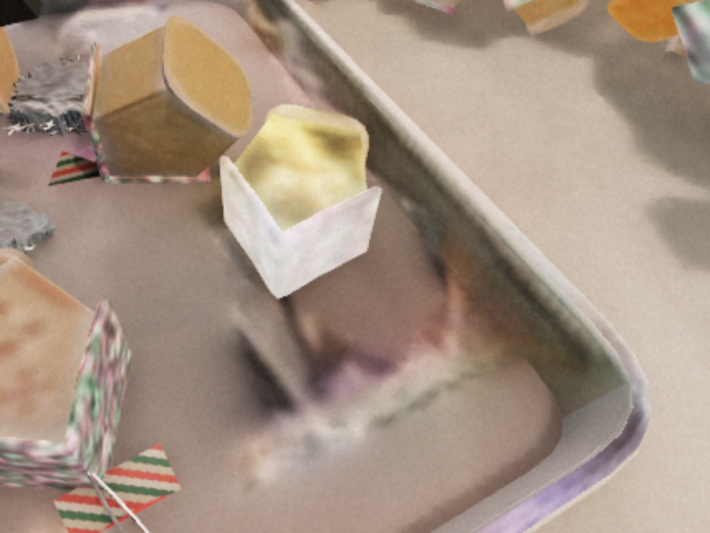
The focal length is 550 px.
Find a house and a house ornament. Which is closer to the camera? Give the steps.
House: pixel (308, 217), depth ≈ 22.4 cm
House ornament: pixel (35, 406), depth ≈ 16.3 cm
Depths: 16.3 < 22.4
Answer: house ornament
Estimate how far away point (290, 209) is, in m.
0.225
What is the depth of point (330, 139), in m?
0.254
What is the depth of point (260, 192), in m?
0.229
